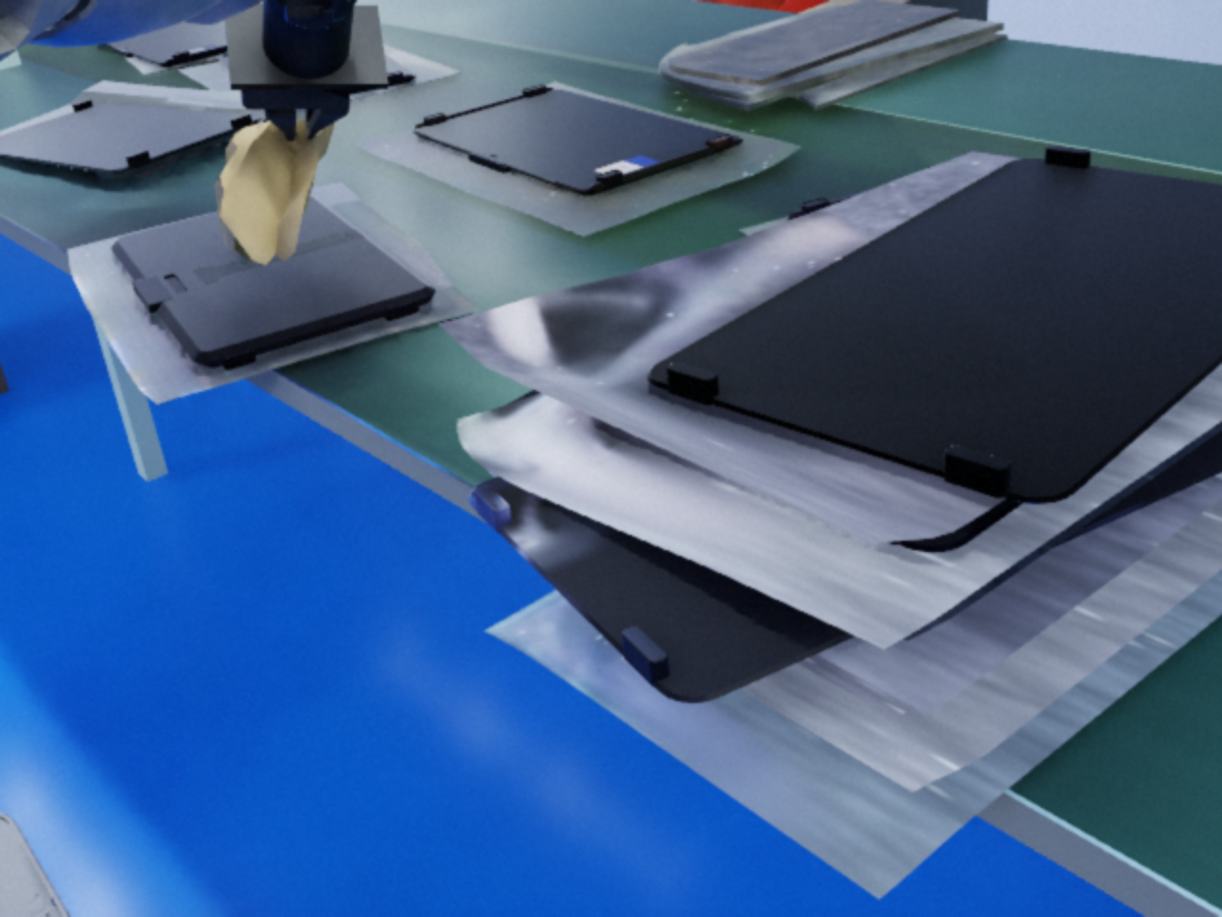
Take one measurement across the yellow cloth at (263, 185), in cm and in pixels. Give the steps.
True size ≈ 6.1 cm
Edge pixels: (221, 172), (309, 200)
Apparent size = √((309 − 221)² + (200 − 172)²) = 92 px
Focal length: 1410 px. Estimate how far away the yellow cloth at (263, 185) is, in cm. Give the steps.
Depth = focal length × true size ÷ apparent size = 1410 × 6.1 ÷ 92 = 93.5 cm
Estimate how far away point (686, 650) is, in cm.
55.7
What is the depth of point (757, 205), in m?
1.248
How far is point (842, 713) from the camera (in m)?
0.574
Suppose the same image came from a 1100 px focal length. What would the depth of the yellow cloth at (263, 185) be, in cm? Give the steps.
Depth = focal length × true size ÷ apparent size = 1100 × 6.1 ÷ 92 = 72.9 cm
